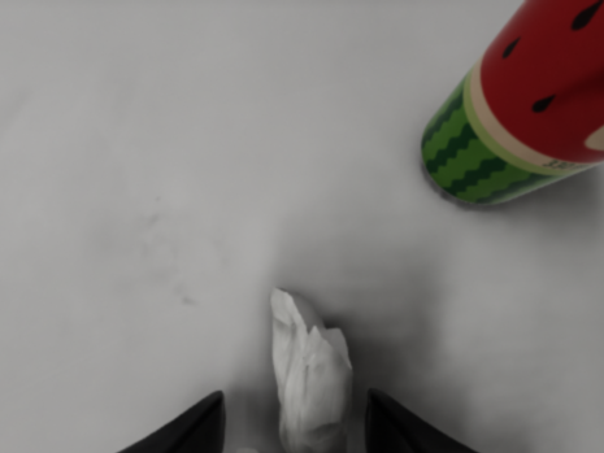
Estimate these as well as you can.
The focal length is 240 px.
To bring the fingertips to the surface at 278,162, the gripper must move 0.4 inches to the left, 4.4 inches up and 0.9 inches forward.
To point straight at the surface at 434,65, the robot's hand shifts in its camera picture up.
The lateral correction needed for the surface at 434,65 is to the right.
For the fingertips to be even with the surface at 212,95, the arm must advance 1.1 inches.
The camera sees the surface at 434,65 at a depth of 5.6 inches.
The surface at 212,95 lies to the gripper's left.
